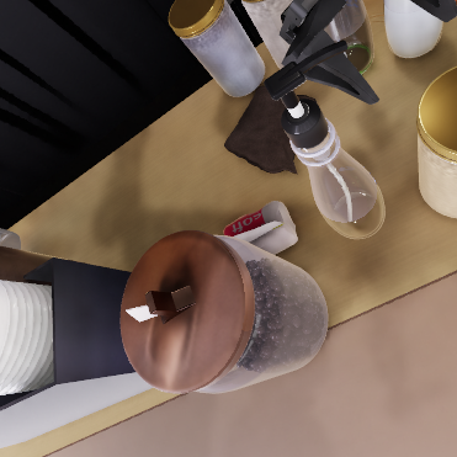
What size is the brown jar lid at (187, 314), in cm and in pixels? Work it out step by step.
Real span ≈ 11.7 cm
Endpoints: (187, 230), (187, 392)
Apparent span = 392 − 230 = 162 px
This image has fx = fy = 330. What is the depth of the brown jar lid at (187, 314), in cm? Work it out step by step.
Depth = focal length × real span / apparent span = 330 × 11.7 / 162 = 23.8 cm
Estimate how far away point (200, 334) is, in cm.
24.2
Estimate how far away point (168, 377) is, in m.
0.242
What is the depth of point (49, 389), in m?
0.264
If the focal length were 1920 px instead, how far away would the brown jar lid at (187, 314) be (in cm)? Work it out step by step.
Depth = focal length × real span / apparent span = 1920 × 11.7 / 162 = 138.7 cm
